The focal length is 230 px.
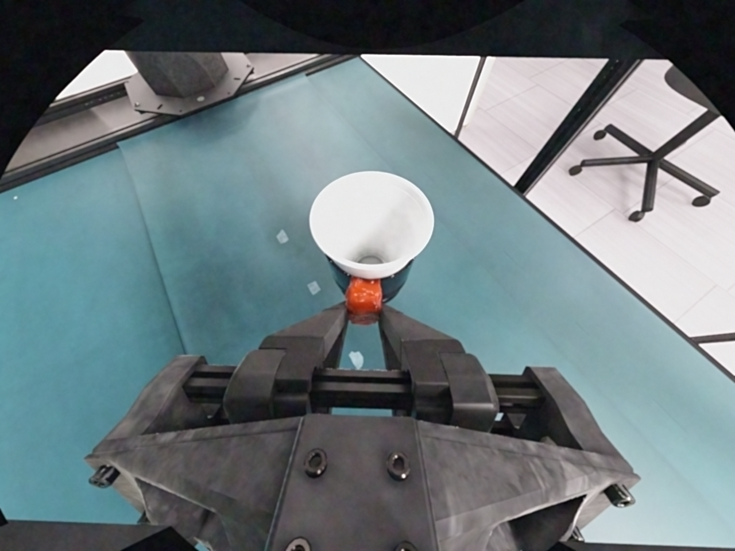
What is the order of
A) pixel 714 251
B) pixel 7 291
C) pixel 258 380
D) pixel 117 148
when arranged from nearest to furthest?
pixel 258 380 < pixel 7 291 < pixel 117 148 < pixel 714 251

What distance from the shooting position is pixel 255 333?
10.18 inches

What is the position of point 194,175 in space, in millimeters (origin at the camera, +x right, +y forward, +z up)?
(-271, 356, 156)

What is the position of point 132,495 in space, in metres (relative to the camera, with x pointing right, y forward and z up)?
(-0.074, 0.071, -0.069)

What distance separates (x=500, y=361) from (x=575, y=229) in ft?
4.306

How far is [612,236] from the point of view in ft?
3.668

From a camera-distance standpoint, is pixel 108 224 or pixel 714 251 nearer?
pixel 108 224

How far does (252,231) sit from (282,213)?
0.154 ft

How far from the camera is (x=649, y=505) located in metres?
0.193

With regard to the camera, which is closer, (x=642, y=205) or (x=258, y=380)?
(x=258, y=380)

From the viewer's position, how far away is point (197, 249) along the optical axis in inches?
11.96

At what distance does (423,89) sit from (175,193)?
116.2cm

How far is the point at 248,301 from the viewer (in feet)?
0.897

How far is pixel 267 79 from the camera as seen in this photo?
425 mm

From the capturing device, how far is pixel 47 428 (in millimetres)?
229

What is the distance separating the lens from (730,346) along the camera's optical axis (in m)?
0.911

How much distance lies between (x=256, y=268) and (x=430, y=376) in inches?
10.74

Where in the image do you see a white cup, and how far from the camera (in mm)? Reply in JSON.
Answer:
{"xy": [352, 222], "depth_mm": 195}
